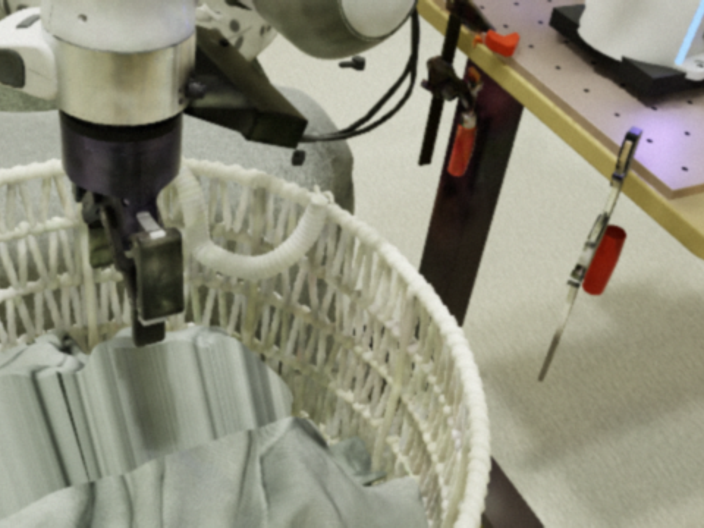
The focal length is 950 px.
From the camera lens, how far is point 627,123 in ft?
3.141

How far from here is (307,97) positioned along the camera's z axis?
3.697ft

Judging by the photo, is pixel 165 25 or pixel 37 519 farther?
pixel 37 519

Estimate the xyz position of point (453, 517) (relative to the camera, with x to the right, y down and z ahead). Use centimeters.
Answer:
(7.2, 17.9, 67.4)

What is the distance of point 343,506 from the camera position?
0.694 meters

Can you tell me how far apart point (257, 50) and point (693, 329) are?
1.037 metres

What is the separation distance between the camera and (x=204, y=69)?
2.012 feet

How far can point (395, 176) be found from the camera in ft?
7.216

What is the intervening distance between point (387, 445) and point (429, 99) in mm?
1787

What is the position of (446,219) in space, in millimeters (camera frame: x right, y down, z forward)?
(131, -62, 1317)

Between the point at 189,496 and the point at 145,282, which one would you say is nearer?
the point at 145,282

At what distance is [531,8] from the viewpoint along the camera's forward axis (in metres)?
1.153

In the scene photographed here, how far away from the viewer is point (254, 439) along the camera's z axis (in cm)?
67.9

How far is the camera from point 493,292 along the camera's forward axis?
1916mm

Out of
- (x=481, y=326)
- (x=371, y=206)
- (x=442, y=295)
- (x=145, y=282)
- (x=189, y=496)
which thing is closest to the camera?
(x=145, y=282)

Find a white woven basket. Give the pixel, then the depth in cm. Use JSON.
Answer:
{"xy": [462, 477], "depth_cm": 64.5}

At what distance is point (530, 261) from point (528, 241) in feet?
0.240

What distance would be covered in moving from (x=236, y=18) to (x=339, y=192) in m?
0.468
